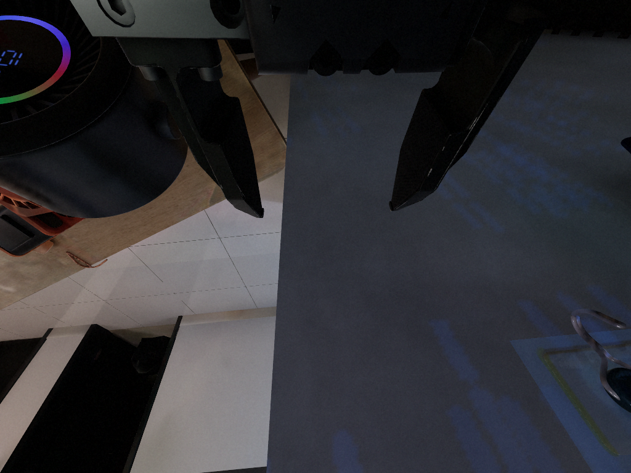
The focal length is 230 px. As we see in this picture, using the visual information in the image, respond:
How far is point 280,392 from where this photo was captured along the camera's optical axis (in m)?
0.120

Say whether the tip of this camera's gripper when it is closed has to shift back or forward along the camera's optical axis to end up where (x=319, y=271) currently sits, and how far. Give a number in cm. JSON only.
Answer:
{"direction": "forward", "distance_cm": 4.8}

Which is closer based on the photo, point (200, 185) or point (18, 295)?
point (200, 185)

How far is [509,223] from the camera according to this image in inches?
7.51

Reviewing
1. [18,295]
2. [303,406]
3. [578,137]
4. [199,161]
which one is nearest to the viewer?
[199,161]

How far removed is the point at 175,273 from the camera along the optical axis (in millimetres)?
1748

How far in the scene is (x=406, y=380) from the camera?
11.9 cm

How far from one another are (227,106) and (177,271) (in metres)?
1.955

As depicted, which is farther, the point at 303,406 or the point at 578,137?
the point at 578,137

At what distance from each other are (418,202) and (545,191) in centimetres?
12.1

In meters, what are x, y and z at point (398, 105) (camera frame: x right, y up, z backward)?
(0.145, 0.230, -0.400)

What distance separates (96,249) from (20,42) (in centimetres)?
40.5

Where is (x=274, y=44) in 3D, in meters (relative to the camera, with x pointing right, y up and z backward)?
(-0.007, 0.032, -0.038)

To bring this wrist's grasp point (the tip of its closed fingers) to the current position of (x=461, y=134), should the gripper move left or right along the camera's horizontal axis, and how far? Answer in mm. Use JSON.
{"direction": "right", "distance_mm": 40}

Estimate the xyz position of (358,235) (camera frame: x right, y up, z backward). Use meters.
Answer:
(0.036, 0.001, -0.193)

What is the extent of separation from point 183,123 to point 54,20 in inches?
7.68

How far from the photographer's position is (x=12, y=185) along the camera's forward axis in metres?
0.153

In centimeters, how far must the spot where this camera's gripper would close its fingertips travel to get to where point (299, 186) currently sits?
13.4

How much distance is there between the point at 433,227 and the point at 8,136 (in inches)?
10.94

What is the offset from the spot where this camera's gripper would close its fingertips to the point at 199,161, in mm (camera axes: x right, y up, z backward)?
(-49, 15, 38)

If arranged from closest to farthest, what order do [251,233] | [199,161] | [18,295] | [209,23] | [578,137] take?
[209,23] → [199,161] → [578,137] → [18,295] → [251,233]

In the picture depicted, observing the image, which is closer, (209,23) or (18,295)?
(209,23)

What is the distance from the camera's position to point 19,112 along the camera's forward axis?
13.9 cm

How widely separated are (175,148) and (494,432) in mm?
294

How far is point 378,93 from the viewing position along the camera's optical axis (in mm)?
452

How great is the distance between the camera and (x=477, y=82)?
6.6 cm

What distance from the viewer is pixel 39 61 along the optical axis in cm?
14.5
